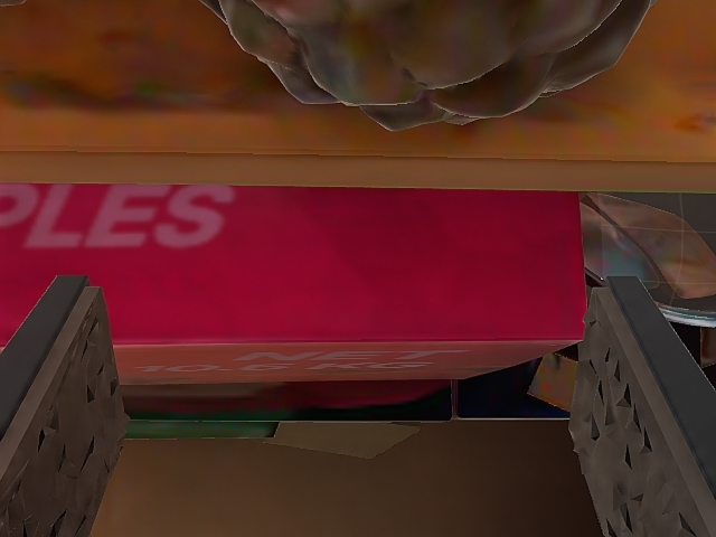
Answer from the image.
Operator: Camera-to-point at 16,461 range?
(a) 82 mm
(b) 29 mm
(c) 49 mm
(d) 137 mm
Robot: (a) 82 mm
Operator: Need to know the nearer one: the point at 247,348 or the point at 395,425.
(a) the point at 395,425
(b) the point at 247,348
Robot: (b) the point at 247,348
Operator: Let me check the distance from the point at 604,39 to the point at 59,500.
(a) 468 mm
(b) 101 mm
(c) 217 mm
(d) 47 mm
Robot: (b) 101 mm
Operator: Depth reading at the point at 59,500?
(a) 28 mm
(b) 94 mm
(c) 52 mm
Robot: (b) 94 mm
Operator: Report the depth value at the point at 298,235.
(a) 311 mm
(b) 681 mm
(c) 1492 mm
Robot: (a) 311 mm
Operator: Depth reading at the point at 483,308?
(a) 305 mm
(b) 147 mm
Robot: (a) 305 mm
